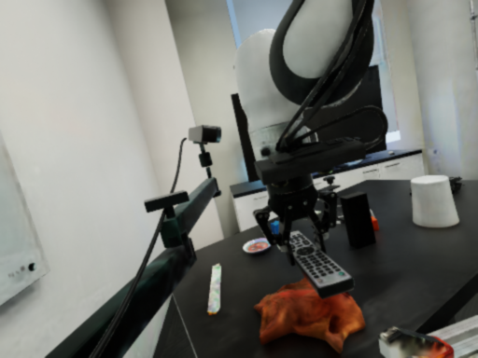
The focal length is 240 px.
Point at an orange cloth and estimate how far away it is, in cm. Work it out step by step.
Pixel: (293, 301)
Edge pixels: (253, 308), (363, 320)
Size in the image = sqrt((363 - 253)^2 + (320 - 308)^2) = 111 px
Physical size: about 17.8 cm
Depth = focal length * physical size / size in the image = 240 * 17.8 / 111 = 38.5 cm
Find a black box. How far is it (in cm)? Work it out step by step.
Pixel: (360, 234)
Edge pixels: (352, 193), (363, 246)
Size in the image = sqrt((363 - 352)^2 + (246 - 193)^2) = 54 px
Physical size: about 13.1 cm
Depth = focal length * physical size / size in the image = 240 * 13.1 / 54 = 58.2 cm
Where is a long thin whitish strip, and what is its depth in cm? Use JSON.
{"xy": [215, 304], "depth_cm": 47.8}
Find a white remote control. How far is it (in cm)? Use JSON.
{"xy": [329, 270], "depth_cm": 32.8}
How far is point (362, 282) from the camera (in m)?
0.443
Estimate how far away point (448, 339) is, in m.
0.297
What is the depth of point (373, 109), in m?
0.299
